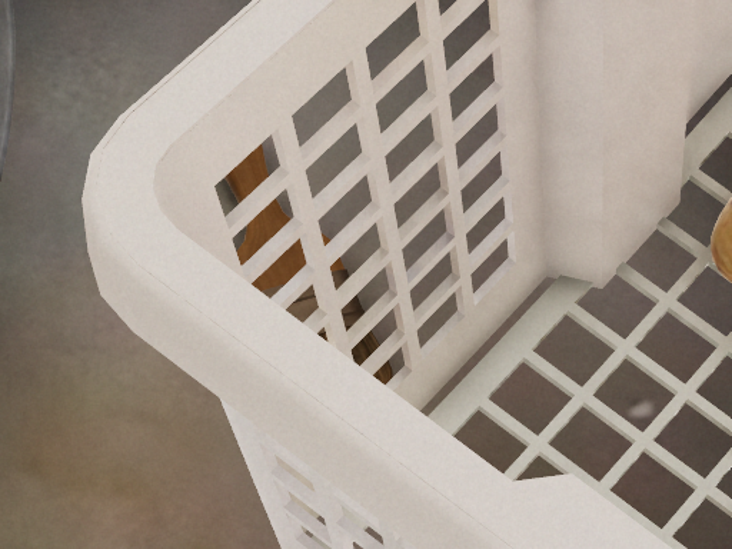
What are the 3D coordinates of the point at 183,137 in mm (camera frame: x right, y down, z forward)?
(-29, -22, 365)

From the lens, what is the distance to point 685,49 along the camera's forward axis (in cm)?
49.4

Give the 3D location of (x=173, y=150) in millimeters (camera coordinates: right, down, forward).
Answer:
(-31, -20, 365)

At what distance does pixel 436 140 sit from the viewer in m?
0.449

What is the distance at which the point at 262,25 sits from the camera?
1.232 feet

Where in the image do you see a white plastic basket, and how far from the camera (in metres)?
(170, 269), 0.352 metres

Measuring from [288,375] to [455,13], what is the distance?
103 mm

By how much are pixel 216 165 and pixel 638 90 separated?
0.444 ft

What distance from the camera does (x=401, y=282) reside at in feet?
1.545

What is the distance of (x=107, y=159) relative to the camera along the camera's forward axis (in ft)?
1.184

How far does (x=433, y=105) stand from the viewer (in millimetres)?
435

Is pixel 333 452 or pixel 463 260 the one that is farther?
pixel 463 260

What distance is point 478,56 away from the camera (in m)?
0.438

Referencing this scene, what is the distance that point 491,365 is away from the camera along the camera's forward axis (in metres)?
0.527

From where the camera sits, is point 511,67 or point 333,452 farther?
point 511,67

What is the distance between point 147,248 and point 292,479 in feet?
0.302

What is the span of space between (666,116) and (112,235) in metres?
0.190

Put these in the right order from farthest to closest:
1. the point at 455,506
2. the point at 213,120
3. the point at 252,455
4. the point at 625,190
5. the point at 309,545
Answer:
the point at 625,190, the point at 309,545, the point at 252,455, the point at 213,120, the point at 455,506
